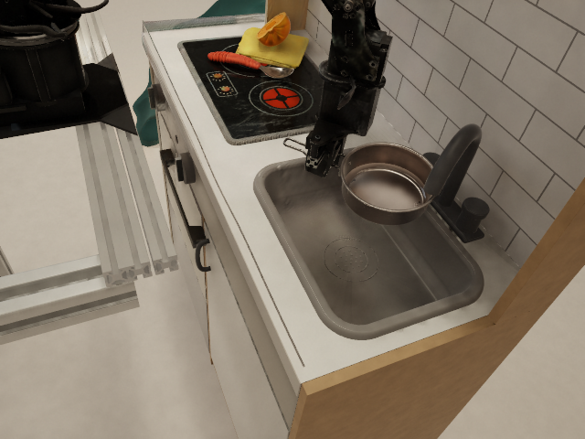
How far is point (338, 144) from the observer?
0.447m

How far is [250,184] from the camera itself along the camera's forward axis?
0.553m

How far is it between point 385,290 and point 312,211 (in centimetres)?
14.0

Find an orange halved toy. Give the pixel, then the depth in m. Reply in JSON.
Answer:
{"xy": [282, 24], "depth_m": 0.733}

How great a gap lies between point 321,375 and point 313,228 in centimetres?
22.4

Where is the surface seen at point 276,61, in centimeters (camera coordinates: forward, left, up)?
(73.8, 2.5, 24.2)

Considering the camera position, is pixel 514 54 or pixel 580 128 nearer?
pixel 580 128

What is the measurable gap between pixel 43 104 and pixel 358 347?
0.395 meters

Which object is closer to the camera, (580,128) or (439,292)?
(580,128)

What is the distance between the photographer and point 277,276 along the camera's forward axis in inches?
18.31

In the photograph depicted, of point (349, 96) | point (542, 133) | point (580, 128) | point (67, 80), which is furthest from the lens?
point (67, 80)

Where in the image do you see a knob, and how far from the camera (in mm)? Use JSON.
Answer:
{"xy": [158, 102], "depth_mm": 741}

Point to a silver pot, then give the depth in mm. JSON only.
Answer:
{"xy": [377, 171], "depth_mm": 508}

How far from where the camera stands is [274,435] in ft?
1.766

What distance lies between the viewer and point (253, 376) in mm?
575

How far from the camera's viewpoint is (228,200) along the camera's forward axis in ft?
1.743

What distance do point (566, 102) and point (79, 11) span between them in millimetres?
463

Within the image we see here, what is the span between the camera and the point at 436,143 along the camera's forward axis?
584mm

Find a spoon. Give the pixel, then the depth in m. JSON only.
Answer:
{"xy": [215, 57], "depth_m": 0.721}

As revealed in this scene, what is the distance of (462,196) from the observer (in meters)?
0.561

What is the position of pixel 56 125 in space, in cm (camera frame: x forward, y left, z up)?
(50.5, 24.8, 9.8)
